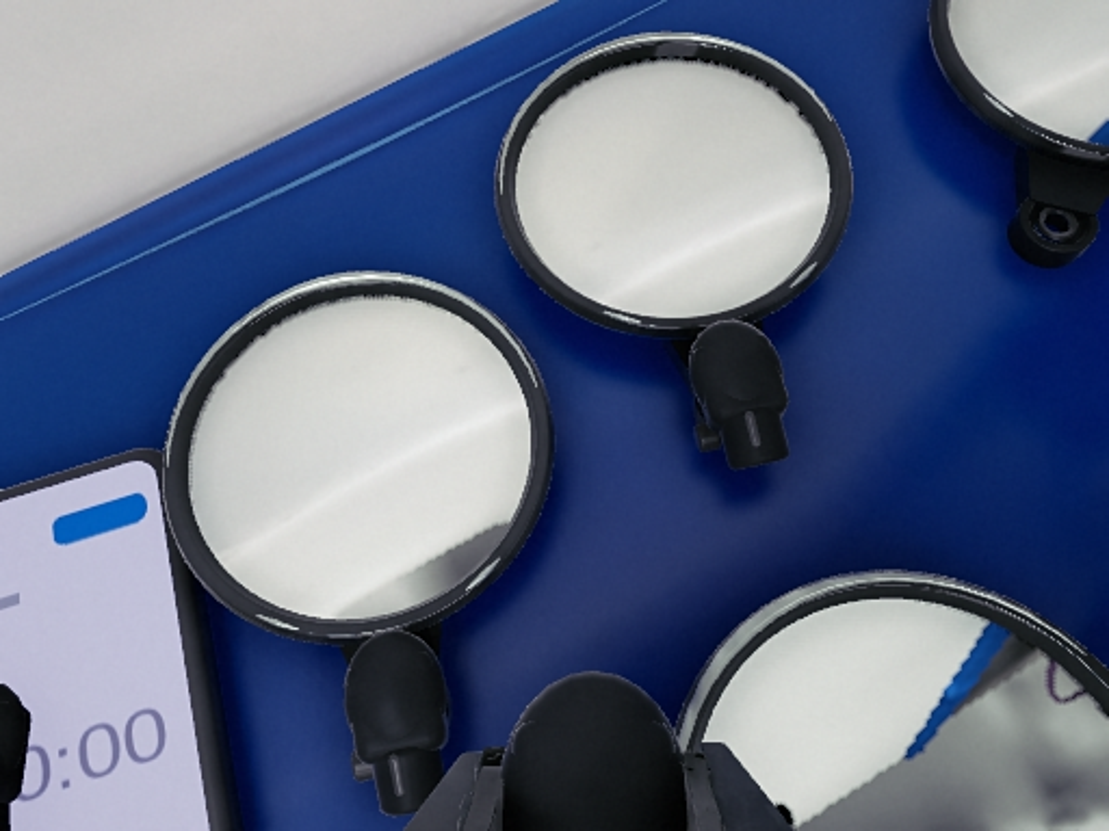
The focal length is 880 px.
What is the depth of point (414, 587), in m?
0.172
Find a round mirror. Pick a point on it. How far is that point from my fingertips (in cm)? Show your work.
Where the fingertips would meet: at (595, 795), depth ≈ 9.4 cm
Round mirror: at (429, 464), depth ≈ 18.0 cm
Forward = object depth − fingertip depth = 18.0 − 9.4 = 8.6 cm
Right of the fingertips ≈ -3.0 cm
Down from the fingertips ≈ -3.1 cm
Straight-line distance = √(forward² + right² + down²) = √(8.6² + (-3.0)² + (-3.1)²) = 9.6 cm
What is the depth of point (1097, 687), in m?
0.143
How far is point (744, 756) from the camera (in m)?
0.144
